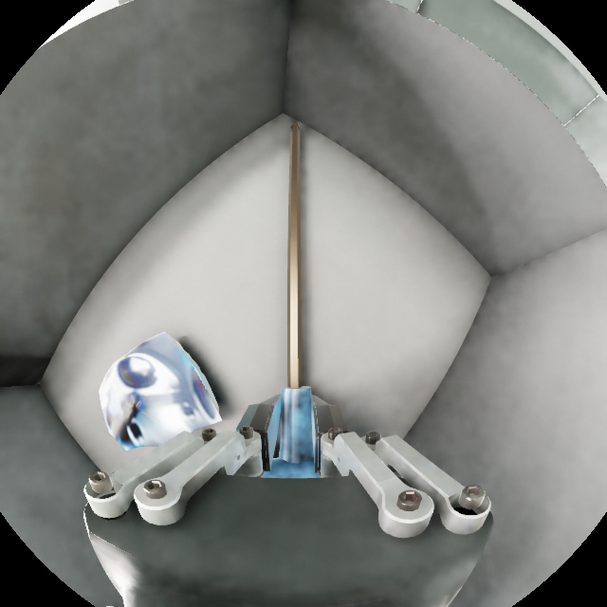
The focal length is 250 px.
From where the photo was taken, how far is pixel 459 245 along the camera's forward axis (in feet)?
0.659

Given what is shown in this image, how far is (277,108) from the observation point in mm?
196

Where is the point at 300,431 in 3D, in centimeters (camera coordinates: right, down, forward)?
(-0.2, 7.0, 12.7)

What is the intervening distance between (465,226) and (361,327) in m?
0.130

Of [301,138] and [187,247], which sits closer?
[187,247]

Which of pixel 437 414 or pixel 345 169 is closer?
pixel 437 414

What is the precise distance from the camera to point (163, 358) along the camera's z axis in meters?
0.131

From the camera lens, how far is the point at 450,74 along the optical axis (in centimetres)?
8.9

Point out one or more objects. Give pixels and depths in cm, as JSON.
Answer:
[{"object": "crumpled shiny packet", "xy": [138, 390], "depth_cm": 11.3}]

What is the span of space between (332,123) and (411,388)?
0.764 ft

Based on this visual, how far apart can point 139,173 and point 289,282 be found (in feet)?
0.426

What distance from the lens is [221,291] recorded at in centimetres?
17.1

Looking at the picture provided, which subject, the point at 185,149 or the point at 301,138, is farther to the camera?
the point at 301,138

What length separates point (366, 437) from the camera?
75 mm

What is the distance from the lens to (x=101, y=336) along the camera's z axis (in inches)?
6.05

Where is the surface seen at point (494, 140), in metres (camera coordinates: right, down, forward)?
(0.122, -0.104, 0.105)

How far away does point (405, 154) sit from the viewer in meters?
0.168

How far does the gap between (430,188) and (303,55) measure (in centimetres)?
15.3
